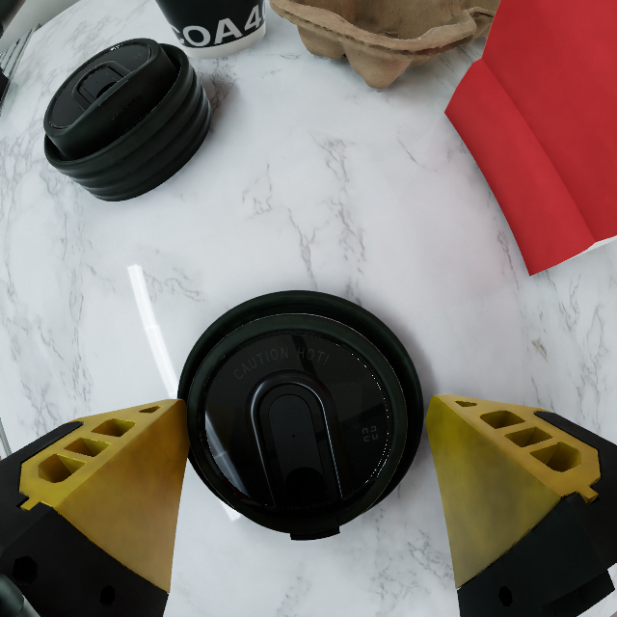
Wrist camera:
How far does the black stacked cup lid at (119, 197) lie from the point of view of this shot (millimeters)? 134
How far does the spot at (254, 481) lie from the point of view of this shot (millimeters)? 86
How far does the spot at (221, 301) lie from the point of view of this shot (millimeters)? 129
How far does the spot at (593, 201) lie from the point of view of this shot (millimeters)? 74
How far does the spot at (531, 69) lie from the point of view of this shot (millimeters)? 70
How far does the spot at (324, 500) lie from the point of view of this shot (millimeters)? 84
